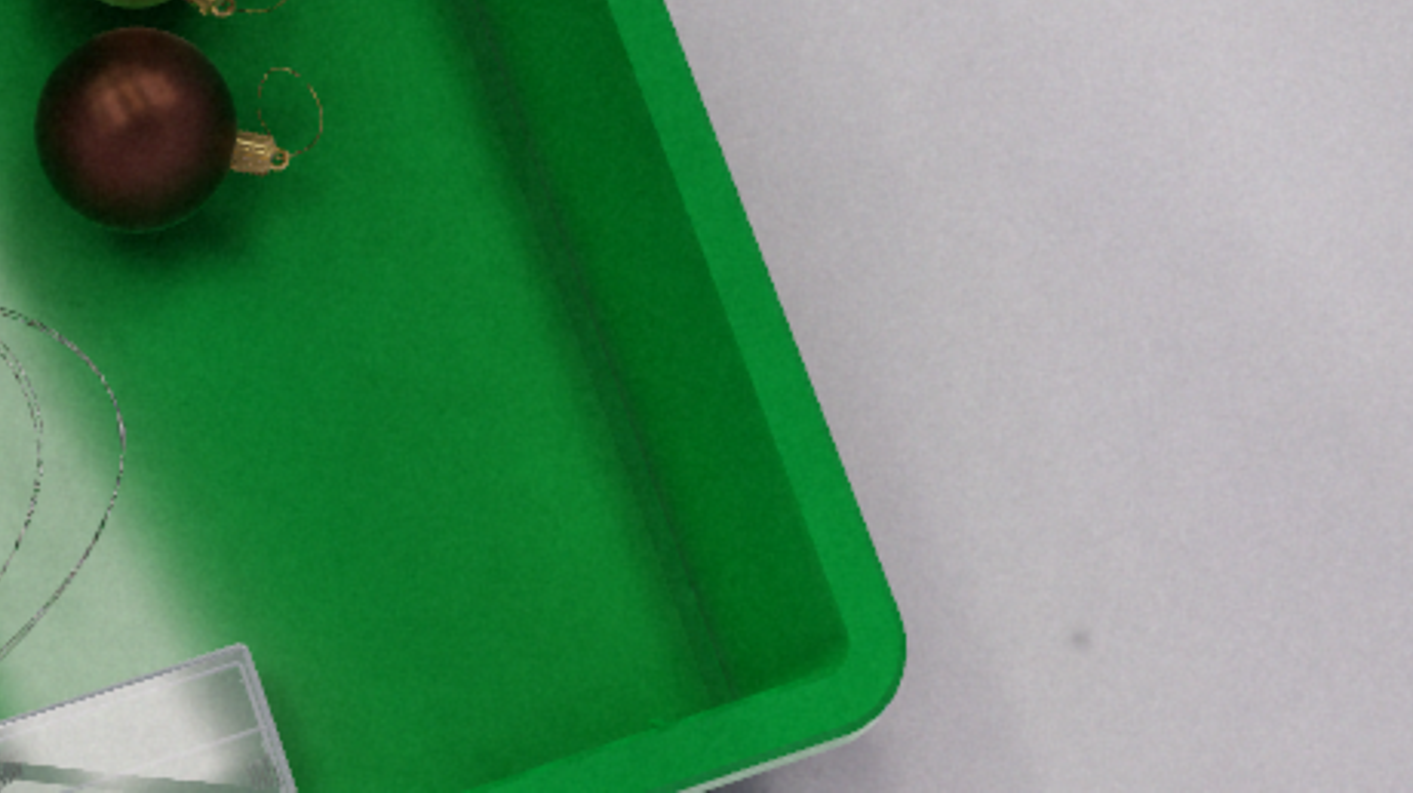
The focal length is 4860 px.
Q: In the real world, how wide is the brown ball ornament near 145,130? Answer in a sentence.
A: A grasp on the brown ball ornament near 145,130 requires a jaw opening of about 3.9 cm.
Q: Quick one: depth of the brown ball ornament near 145,130? Answer in a sentence.
A: The distance from the camera to the brown ball ornament near 145,130 comes out to 92.7 cm.
